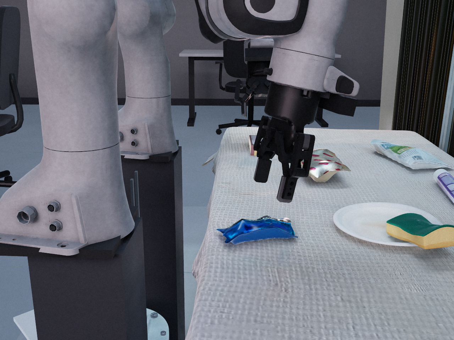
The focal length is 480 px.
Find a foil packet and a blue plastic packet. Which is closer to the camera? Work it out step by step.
Foil packet: at (328, 163), depth ≈ 100.9 cm
Blue plastic packet: at (238, 231), depth ≈ 71.9 cm
Compare the depths: 71.9 < 100.9
Answer: blue plastic packet
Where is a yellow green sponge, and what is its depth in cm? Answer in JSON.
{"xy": [432, 233], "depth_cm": 66.9}
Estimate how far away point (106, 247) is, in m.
0.691
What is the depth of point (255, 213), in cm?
85.6
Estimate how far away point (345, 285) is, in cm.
62.0
